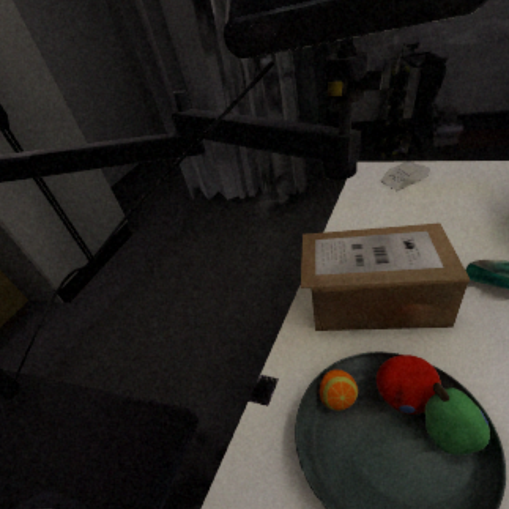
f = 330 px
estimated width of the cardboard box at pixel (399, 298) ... 250 millimeters
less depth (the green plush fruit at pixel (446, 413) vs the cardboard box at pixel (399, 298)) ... The green plush fruit
